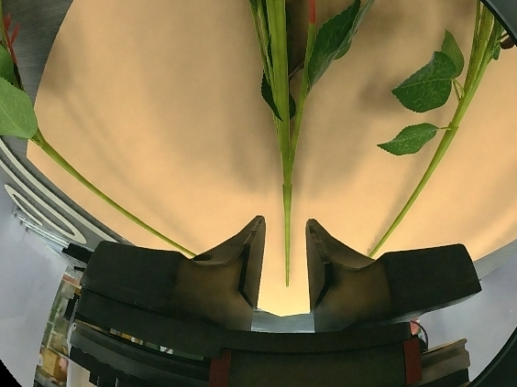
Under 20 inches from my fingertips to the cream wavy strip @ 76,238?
yes
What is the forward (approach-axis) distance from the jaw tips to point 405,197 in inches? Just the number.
0.9
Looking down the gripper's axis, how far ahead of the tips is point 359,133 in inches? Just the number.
1.0
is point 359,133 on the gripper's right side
yes
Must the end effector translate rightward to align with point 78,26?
no
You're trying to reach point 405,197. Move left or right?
right
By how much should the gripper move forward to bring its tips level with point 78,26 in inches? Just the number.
1.1
